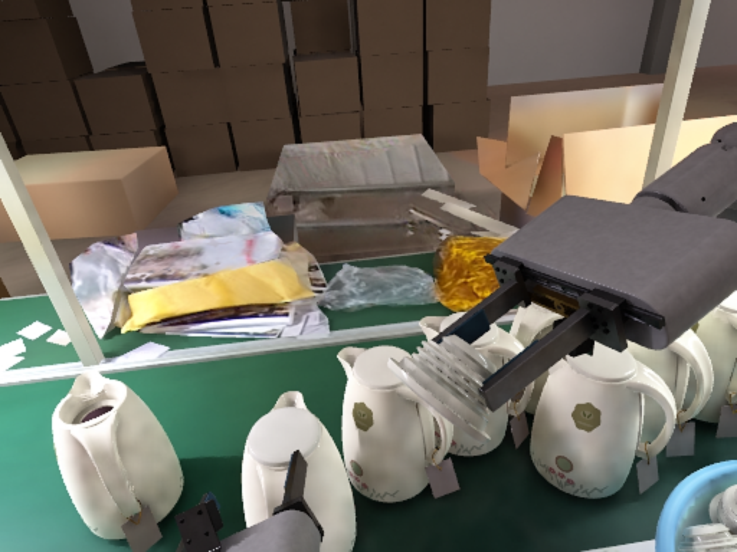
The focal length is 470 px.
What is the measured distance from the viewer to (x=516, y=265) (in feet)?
1.230

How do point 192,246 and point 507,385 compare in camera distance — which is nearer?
point 507,385

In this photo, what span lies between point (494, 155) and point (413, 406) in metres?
1.466

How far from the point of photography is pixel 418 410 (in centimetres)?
63.8

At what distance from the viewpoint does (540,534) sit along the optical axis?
2.136ft

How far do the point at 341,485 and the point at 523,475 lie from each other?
31.4cm

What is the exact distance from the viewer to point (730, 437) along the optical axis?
0.767 m

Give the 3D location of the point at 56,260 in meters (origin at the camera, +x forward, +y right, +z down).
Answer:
(0.919, -0.604, -0.029)

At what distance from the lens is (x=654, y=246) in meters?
0.317

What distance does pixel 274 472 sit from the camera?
0.522 m

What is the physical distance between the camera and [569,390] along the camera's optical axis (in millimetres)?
633

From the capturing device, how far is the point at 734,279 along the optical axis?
298 mm

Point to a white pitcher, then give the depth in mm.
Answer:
(590, 411), 617 mm

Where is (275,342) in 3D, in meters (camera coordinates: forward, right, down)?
(1.043, -0.204, 0.147)

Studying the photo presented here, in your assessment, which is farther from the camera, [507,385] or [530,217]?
[530,217]

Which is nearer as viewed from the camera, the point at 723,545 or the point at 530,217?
the point at 723,545

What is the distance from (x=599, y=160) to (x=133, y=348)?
4.315ft

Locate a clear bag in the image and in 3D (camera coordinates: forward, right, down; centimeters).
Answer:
(402,289), at (115.6, 8.2, 3.3)

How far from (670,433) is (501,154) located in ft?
4.642
